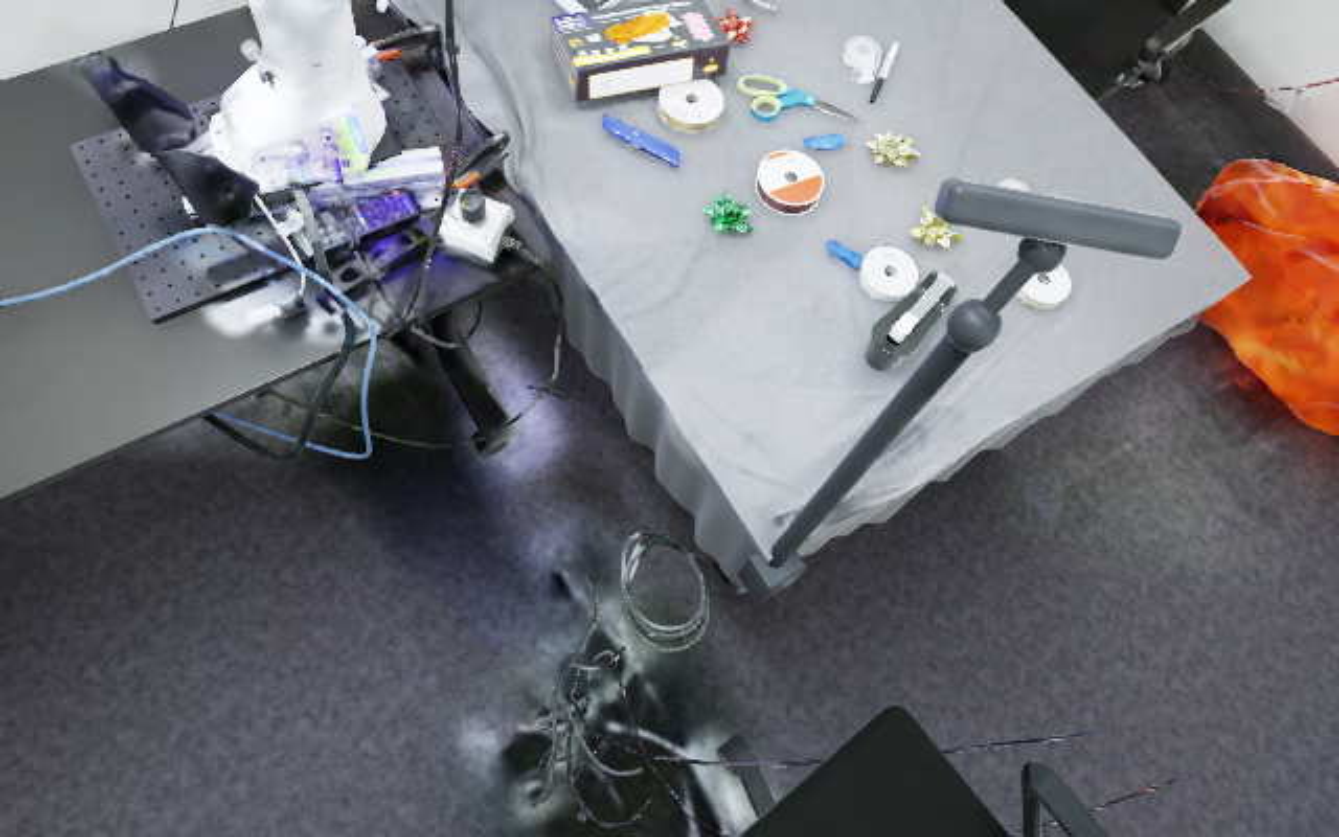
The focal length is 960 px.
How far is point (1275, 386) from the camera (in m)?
2.148
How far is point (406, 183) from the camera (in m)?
1.321
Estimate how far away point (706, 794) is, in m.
1.760
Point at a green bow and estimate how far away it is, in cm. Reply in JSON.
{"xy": [729, 218], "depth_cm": 137.2}
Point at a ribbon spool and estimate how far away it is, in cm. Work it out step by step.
Position in the image: (779, 183)
Opposite edges: (755, 183), (823, 183)
Size in the image = 823 − 755 = 68 px
Real size ≈ 10.2 cm
Distance from the camera = focal length × real size ÷ size in the image = 960 × 10.2 ÷ 68 = 144.0 cm
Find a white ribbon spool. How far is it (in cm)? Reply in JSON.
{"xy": [896, 289], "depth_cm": 136.4}
